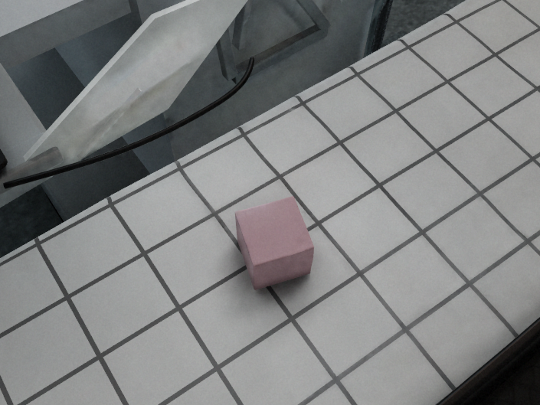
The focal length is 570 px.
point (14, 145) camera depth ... 0.35 m
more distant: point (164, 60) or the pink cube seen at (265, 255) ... point (164, 60)
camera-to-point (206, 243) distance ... 0.33 m
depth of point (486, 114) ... 0.38 m
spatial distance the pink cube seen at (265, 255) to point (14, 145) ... 0.18 m
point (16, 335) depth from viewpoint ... 0.30 m
